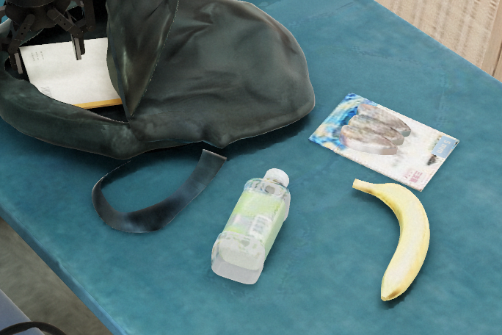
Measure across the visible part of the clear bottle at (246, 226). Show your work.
True size ≈ 6.1 cm
Edges: (229, 218), (274, 239)
Size in the image = sqrt((274 - 229)^2 + (239 - 218)^2) = 50 px
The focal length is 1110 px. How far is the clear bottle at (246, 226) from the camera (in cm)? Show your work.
Depth = focal length * true size / size in the image = 1110 * 6.1 / 50 = 135.4 cm
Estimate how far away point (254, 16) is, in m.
1.574
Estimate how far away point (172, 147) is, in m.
1.440
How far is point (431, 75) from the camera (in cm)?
164.0
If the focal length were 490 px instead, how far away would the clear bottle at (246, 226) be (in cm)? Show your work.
Depth = focal length * true size / size in the image = 490 * 6.1 / 50 = 59.8 cm
